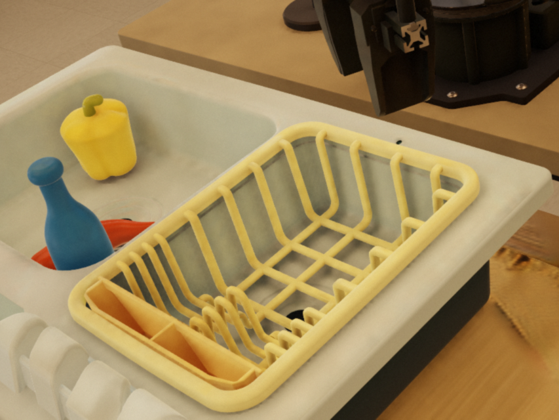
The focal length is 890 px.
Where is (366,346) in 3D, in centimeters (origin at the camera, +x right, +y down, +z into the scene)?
(3.6, 5.7, 37.1)

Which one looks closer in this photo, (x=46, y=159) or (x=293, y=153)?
(x=46, y=159)

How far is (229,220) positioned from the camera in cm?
49.8

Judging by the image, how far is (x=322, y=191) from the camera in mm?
540

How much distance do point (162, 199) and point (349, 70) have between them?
0.819 ft

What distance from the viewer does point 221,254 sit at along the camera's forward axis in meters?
0.499

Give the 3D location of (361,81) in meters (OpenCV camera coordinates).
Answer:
(0.071, -0.112, 0.772)

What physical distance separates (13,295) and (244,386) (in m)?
0.154

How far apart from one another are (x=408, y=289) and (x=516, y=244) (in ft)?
0.581

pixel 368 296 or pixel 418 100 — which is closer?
pixel 418 100

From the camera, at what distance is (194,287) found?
1.611ft

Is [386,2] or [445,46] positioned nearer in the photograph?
[386,2]

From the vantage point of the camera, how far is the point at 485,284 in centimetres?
47.8

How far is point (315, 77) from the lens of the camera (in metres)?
0.795

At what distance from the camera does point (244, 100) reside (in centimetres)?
57.0

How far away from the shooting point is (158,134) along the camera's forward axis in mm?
653

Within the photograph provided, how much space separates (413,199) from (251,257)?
3.82 inches
